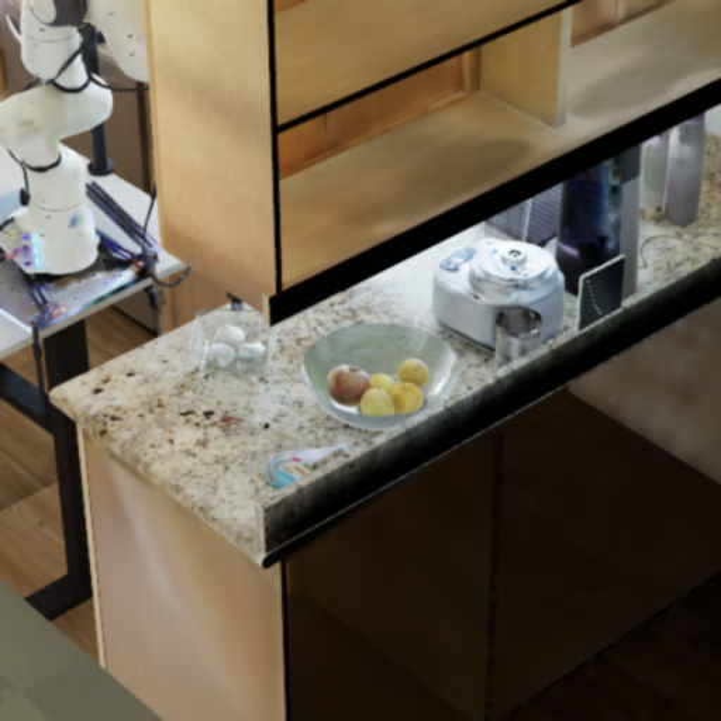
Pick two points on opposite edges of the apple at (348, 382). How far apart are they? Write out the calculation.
Real size ~ 7.9 cm
Edge pixels: (348, 366), (348, 406)
Size in pixels = 406 - 366 = 40 px
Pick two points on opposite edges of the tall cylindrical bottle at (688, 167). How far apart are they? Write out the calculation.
Real size ~ 7.3 cm
Edge pixels: (667, 166), (702, 169)
Size in pixels = sqrt((702 - 667)**2 + (169 - 166)**2) = 35 px
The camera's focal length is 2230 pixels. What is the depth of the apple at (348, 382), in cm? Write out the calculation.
Depth = focal length * real size / size in pixels = 2230 * 7.9 / 40 = 440.4 cm
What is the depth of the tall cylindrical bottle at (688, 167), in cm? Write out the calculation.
Depth = focal length * real size / size in pixels = 2230 * 7.3 / 35 = 465.1 cm
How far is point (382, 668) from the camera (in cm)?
479.4
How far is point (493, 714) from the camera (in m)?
4.679
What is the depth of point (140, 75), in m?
4.093
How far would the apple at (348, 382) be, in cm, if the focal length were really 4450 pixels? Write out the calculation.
Depth = focal length * real size / size in pixels = 4450 * 7.9 / 40 = 878.9 cm
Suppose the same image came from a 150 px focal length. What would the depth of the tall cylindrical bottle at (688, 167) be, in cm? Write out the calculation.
Depth = focal length * real size / size in pixels = 150 * 7.3 / 35 = 31.3 cm
